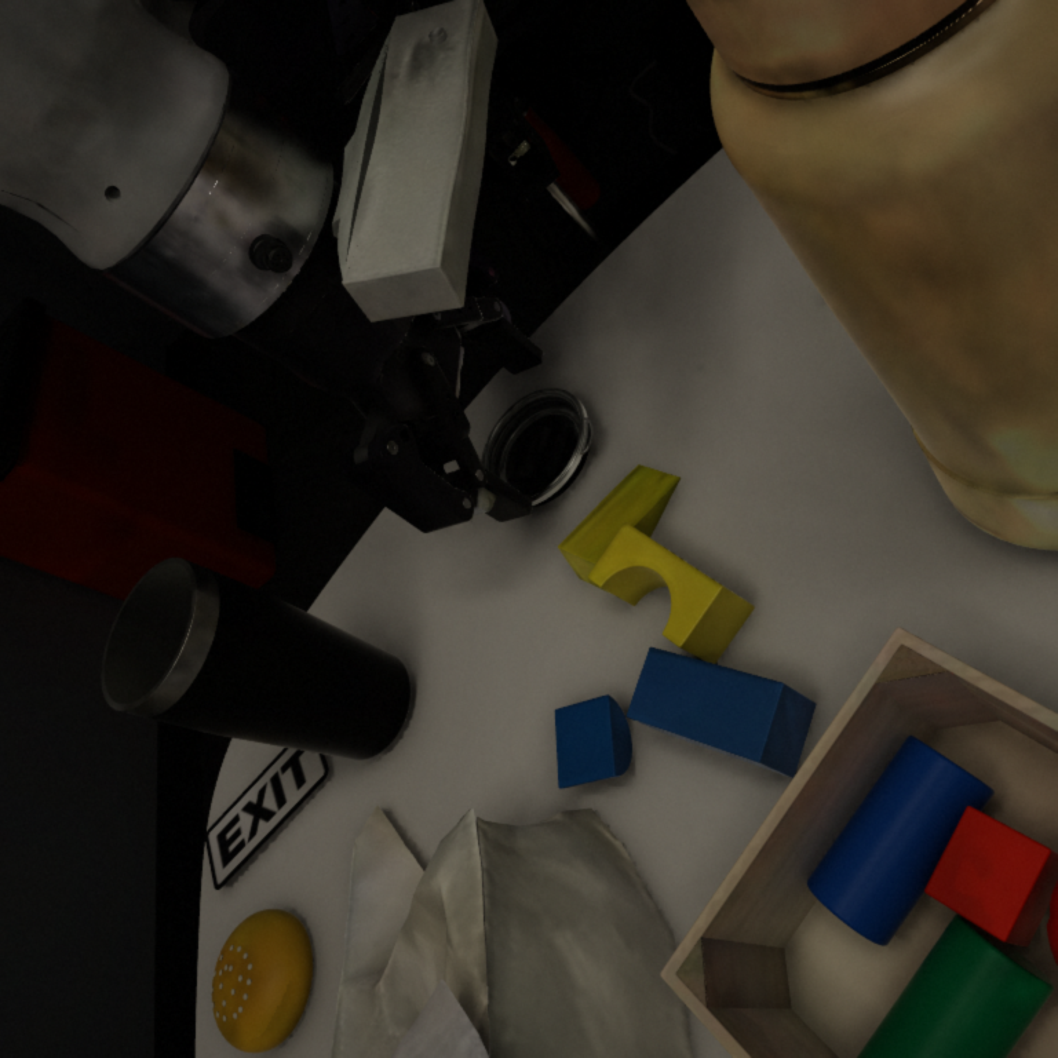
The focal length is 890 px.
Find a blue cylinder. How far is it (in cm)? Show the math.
Location: (897, 825)
Endpoints: (841, 921), (953, 762)
Apparent size = √((953 − 841)² + (921 − 762)²) = 194 px
Real size ≈ 6.0 cm
Depth = focal length × real size ÷ apparent size = 890 × 6.0 ÷ 194 = 27.5 cm
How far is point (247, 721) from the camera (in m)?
0.403
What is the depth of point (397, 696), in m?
0.462
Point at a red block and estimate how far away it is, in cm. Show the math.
Location: (988, 857)
Endpoints: (973, 922), (1020, 832)
Apparent size = √((1020 − 973)² + (922 − 832)²) = 102 px
Real size ≈ 2.9 cm
Depth = focal length × real size ÷ apparent size = 890 × 2.9 ÷ 102 = 25.3 cm
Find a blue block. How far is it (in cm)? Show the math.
Location: (704, 688)
Endpoints: (639, 678), (805, 736)
Apparent size = √((805 − 639)² + (736 − 678)²) = 176 px
Real size ≈ 6.6 cm
Depth = focal length × real size ÷ apparent size = 890 × 6.6 ÷ 176 = 33.4 cm
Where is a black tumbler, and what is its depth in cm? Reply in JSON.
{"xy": [190, 648], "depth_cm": 37.1}
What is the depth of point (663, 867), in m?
0.350
